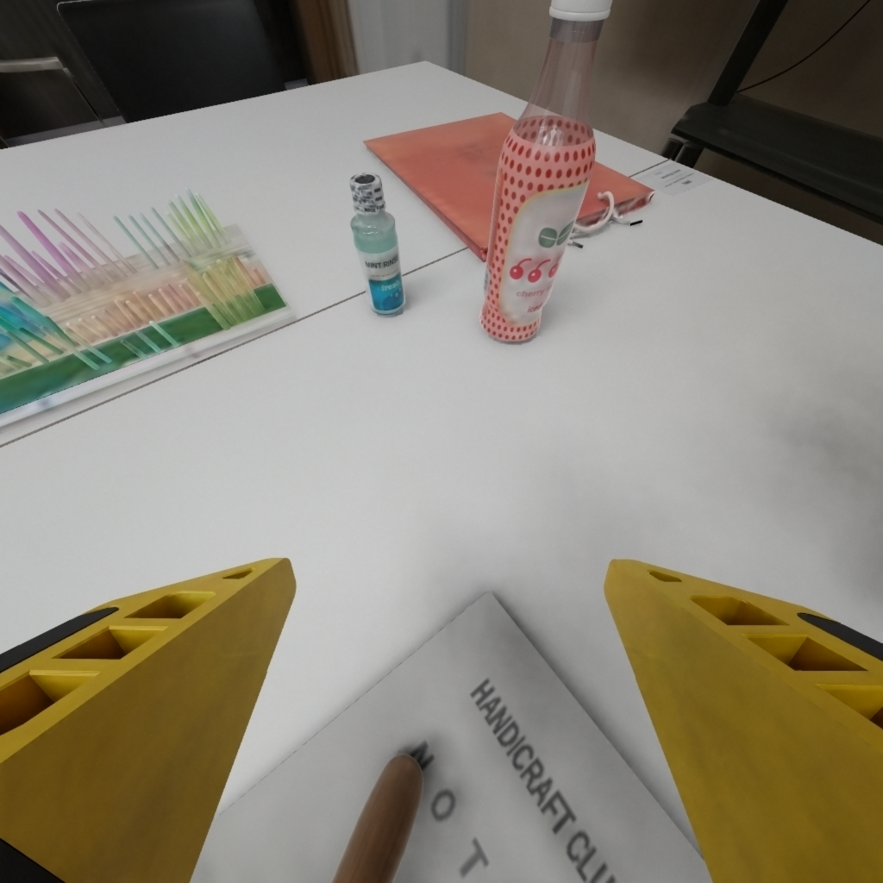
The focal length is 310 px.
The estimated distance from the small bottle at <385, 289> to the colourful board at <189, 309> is 221 mm.
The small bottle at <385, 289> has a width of 38 mm.
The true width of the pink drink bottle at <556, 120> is 61 mm.
